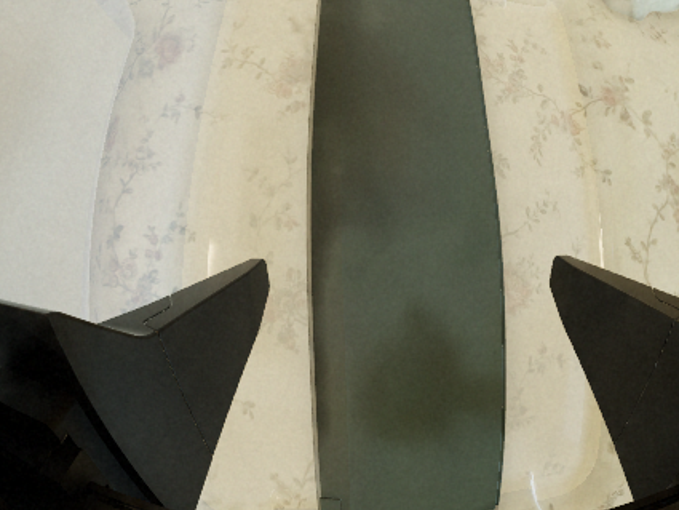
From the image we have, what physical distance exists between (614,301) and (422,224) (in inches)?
6.69

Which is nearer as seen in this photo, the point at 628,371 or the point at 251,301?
the point at 628,371

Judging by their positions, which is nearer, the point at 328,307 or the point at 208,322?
the point at 208,322

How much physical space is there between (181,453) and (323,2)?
29.8 centimetres

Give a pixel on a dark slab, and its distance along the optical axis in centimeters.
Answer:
(443, 376), 22.9 centimeters

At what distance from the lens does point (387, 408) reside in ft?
0.742

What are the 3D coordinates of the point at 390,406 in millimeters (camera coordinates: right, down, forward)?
(30, 96, 226)

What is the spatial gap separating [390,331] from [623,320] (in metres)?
0.169

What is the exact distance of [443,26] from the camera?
0.253 metres

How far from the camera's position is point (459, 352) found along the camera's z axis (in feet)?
0.757

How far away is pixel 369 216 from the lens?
236mm

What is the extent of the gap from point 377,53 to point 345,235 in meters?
0.135

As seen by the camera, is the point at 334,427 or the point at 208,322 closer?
the point at 208,322

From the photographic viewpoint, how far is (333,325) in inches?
9.08

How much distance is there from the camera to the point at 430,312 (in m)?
0.232

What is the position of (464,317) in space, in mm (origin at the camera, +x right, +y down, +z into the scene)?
(78, 41, 233)

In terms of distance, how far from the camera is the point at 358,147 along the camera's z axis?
24.0cm

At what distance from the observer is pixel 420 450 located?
225 mm
